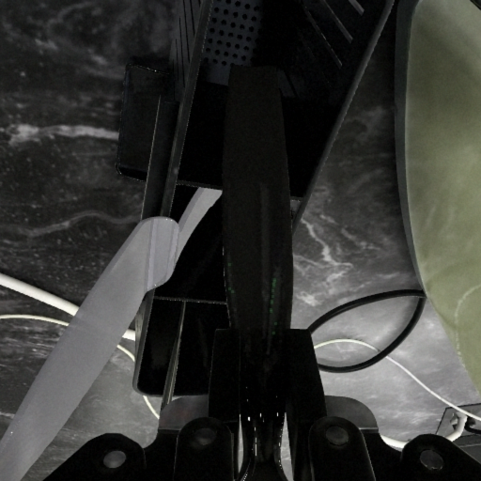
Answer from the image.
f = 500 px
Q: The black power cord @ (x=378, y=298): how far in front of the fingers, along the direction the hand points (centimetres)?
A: 23.4 cm
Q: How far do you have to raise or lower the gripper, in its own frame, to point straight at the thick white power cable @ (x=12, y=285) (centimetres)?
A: down 9.7 cm
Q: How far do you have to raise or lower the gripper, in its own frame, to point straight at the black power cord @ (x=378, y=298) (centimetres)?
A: down 12.4 cm
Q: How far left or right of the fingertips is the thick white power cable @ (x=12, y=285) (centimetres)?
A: left 17.9 cm
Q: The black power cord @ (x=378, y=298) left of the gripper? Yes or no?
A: no
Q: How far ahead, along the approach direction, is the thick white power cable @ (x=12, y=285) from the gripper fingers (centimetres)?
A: 20.9 cm
